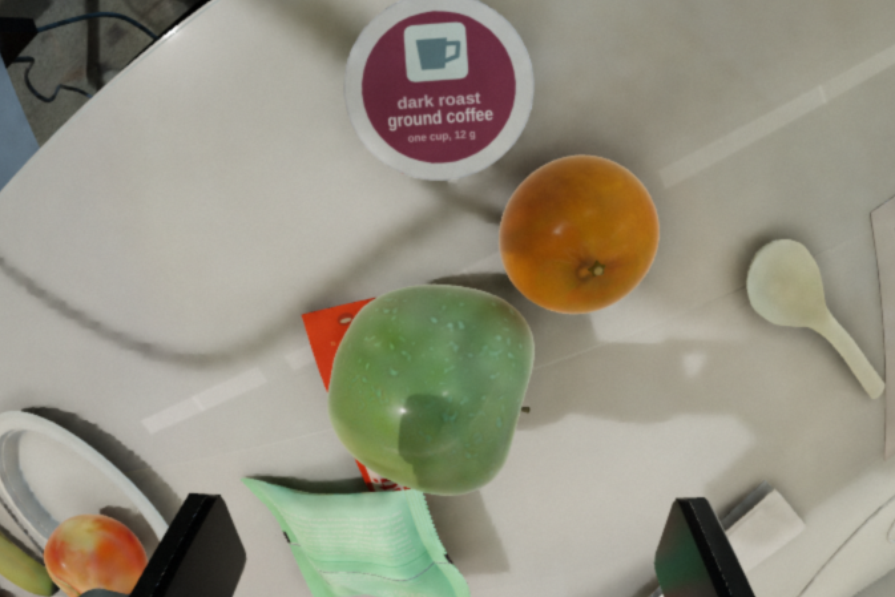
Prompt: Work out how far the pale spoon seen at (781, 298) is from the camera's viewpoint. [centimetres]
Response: 20.1

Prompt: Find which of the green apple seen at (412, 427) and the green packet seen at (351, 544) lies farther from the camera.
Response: green packet

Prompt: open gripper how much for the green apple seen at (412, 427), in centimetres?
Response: 5.9

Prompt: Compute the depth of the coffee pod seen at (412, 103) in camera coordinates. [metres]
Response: 0.134

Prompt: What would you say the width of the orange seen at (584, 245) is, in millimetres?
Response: 50

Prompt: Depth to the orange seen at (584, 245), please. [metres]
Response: 0.147

